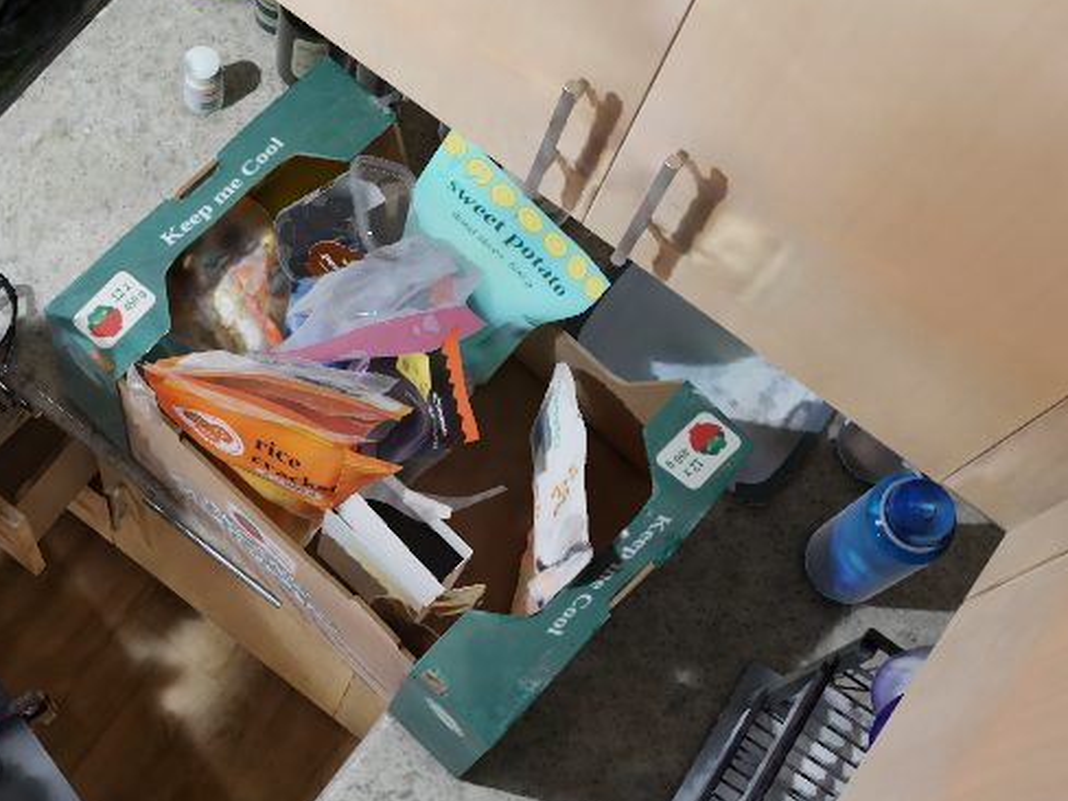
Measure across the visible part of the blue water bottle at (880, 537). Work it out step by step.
Actual size ≈ 9.2 cm
Endpoints: (853, 503), (910, 575)
Apparent size = √((910 − 853)² + (575 − 503)²) = 92 px
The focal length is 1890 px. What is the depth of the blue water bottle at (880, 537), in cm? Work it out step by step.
Distance from the camera = focal length × actual size ÷ apparent size = 1890 × 9.2 ÷ 92 = 189.0 cm
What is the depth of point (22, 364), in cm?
213.5
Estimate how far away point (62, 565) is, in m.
2.926
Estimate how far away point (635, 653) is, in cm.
208.5
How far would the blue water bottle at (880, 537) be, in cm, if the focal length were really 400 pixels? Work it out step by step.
Distance from the camera = focal length × actual size ÷ apparent size = 400 × 9.2 ÷ 92 = 40.0 cm
